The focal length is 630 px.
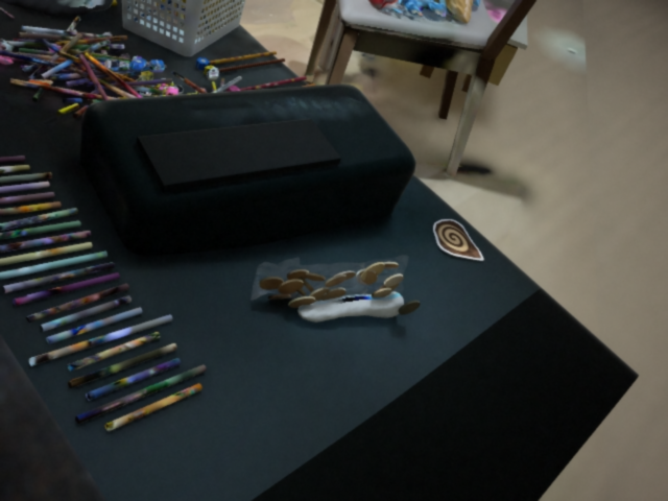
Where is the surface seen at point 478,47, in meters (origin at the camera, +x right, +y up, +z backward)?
(0.362, 0.508, -1.571)

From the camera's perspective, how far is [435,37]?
1.534 metres

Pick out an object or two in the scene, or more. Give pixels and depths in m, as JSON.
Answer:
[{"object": "white basket", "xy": [153, 23], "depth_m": 1.172}, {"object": "pencil", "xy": [112, 265], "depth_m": 0.741}, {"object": "black box", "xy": [280, 183], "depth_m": 0.833}, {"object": "cushioned stool", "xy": [472, 53], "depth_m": 1.582}]

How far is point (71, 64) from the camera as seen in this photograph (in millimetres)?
1025

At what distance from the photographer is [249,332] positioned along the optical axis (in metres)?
0.770

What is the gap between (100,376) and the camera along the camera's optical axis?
2.047ft

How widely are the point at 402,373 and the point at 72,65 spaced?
0.722 meters

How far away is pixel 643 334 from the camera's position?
170.0 cm

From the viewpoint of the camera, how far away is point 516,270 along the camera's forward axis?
1.065 metres

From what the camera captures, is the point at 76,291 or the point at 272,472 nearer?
the point at 272,472

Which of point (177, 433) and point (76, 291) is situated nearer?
point (177, 433)

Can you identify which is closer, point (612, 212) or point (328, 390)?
point (328, 390)

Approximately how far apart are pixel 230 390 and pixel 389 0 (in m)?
1.107

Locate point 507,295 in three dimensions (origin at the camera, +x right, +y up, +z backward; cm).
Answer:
(27.9, -7.3, -100.9)

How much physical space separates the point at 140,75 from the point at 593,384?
2.940 feet

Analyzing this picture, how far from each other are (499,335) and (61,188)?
25.50 inches

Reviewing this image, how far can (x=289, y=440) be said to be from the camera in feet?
2.219

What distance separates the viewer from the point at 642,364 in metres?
1.629
